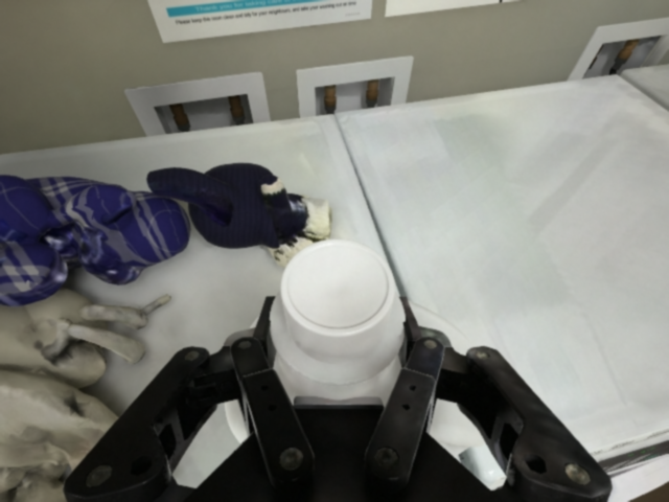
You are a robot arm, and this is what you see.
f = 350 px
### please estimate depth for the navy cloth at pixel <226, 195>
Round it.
44 centimetres

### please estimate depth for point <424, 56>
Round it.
82 centimetres

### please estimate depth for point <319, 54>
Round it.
75 centimetres

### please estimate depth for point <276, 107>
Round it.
82 centimetres

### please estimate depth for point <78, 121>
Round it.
73 centimetres

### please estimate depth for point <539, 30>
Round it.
84 centimetres

